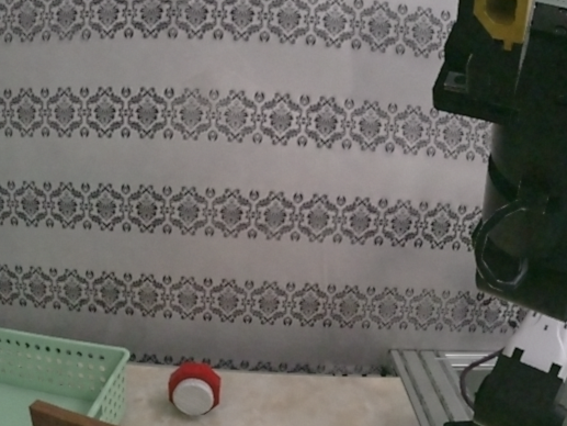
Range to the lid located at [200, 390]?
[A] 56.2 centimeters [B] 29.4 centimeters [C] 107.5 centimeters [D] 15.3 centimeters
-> [A]
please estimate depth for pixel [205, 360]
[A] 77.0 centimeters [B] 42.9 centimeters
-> [A]
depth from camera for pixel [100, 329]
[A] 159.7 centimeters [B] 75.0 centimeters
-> [B]
